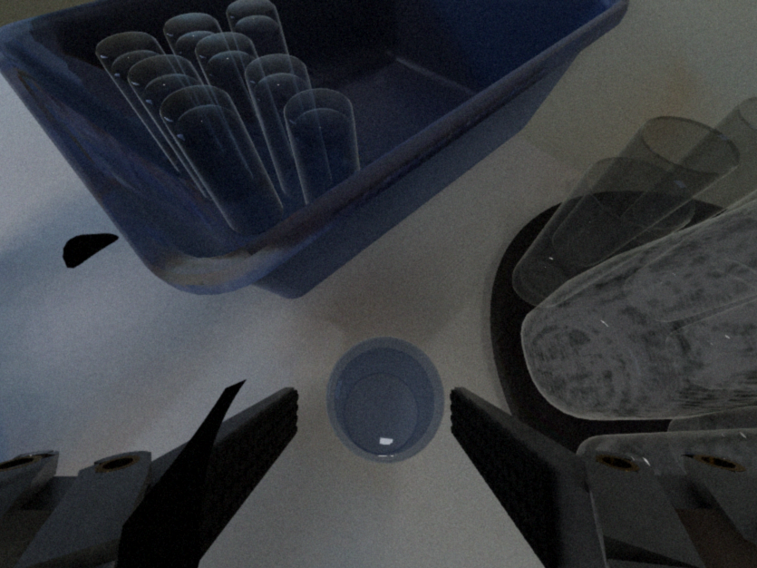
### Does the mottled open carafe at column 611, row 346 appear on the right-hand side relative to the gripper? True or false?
True

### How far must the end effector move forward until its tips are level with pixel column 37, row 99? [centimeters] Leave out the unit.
2.8

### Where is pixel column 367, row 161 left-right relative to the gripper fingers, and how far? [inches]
left 0.5

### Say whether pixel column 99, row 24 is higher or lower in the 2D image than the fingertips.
Higher

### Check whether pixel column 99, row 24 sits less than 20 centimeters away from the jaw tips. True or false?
False

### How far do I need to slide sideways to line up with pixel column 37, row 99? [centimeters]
left 23.5

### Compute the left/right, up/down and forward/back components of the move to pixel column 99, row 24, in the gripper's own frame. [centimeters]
left 27.5 / up 33.7 / forward 9.1

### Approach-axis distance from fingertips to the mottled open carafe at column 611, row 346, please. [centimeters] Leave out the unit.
1.3

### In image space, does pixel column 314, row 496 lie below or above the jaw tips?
Below

